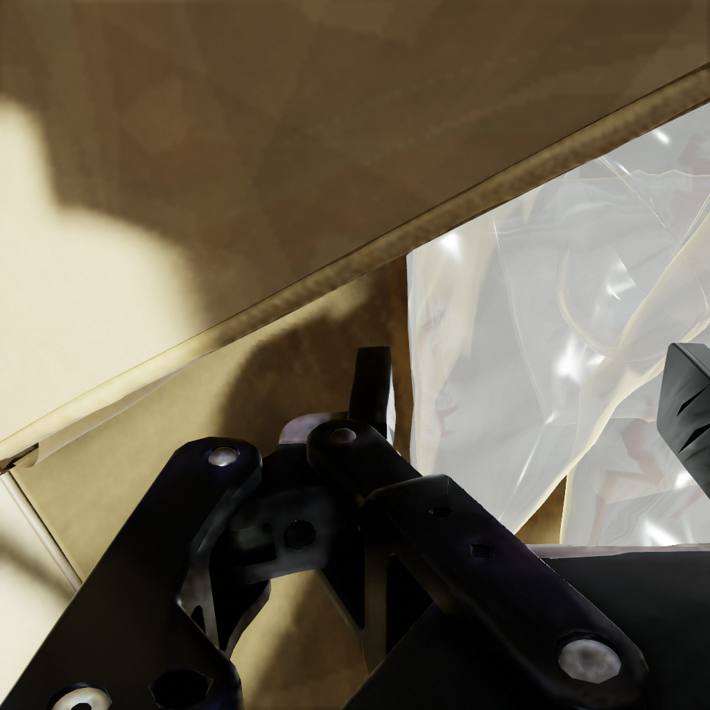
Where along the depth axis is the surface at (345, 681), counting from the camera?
I'd say 170mm.

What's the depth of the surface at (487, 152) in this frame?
67mm.

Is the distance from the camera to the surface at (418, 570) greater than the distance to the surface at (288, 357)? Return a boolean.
false

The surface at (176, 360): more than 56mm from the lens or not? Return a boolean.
true

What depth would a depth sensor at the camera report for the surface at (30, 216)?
The depth is 88mm.

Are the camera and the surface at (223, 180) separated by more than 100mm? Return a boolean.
false

